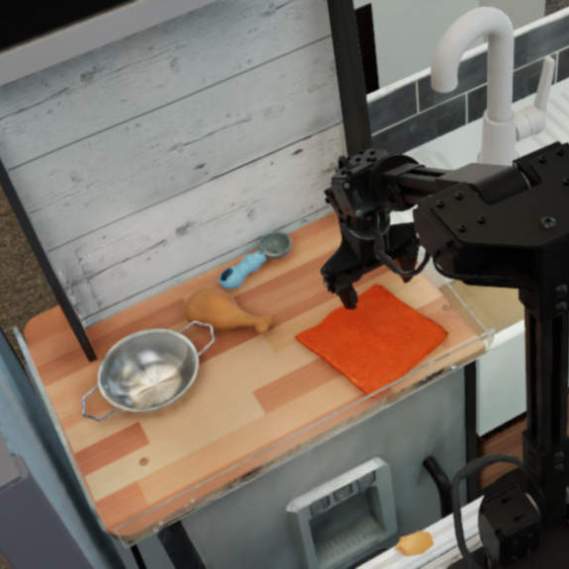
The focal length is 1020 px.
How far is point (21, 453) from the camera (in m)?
0.656
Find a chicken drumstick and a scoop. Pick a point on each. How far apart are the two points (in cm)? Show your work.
Chicken drumstick: at (227, 316), depth ≈ 103.2 cm
Scoop: at (270, 247), depth ≈ 111.2 cm
Gap in the image plane ≈ 8.1 cm
Depth gap = 111.2 − 103.2 = 8.0 cm
Total distance = √(gap in the image plane² + depth gap²) = √(8.1² + 8.0²) = 11.4 cm
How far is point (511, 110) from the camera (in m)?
1.106
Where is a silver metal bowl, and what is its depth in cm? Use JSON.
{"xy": [148, 363], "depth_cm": 103.0}
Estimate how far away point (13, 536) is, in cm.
62.5
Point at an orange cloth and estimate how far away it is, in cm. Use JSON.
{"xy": [404, 339], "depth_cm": 101.3}
